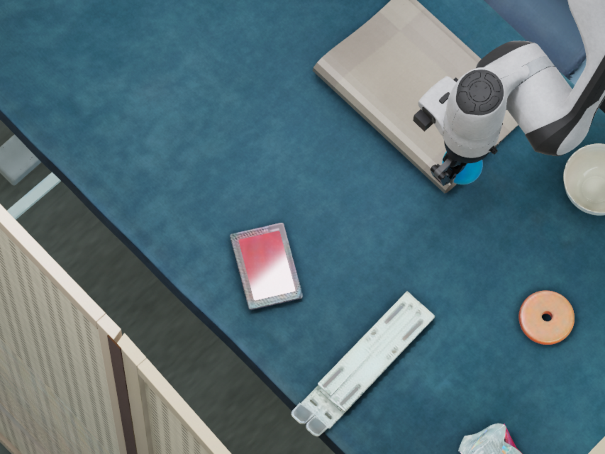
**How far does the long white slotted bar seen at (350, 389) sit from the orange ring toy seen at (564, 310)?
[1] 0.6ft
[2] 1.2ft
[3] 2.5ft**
[2]

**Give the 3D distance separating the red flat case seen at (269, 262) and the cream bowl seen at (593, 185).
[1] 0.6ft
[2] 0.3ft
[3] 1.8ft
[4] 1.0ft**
[3]

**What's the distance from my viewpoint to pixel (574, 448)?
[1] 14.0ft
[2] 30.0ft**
[1]

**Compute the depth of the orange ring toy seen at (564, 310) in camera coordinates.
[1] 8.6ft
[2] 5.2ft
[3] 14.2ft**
[3]

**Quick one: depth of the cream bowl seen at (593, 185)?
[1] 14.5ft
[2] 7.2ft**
[1]

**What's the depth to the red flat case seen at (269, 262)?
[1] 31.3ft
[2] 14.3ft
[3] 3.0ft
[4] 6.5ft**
[2]

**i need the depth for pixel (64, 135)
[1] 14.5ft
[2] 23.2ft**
[1]

